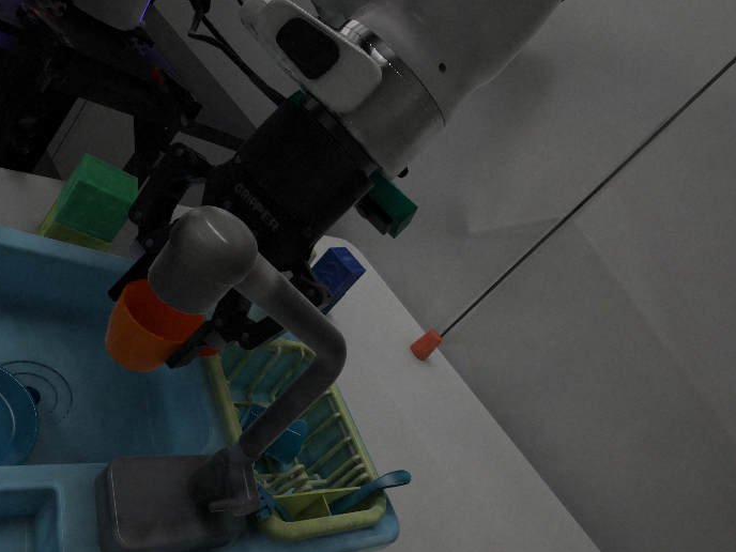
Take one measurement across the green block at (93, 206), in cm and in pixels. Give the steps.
True span ≈ 7.4 cm
Edges: (81, 232), (113, 165)
Apparent span = √((113 − 81)² + (232 − 165)²) = 74 px
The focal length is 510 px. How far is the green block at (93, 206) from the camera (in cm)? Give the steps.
Depth = focal length × true span / apparent span = 510 × 7.4 / 74 = 51.0 cm
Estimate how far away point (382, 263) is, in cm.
116.9
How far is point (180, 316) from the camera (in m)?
0.35
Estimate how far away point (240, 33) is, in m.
1.47
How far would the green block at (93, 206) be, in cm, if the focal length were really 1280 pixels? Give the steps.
Depth = focal length × true span / apparent span = 1280 × 7.4 / 74 = 128.0 cm
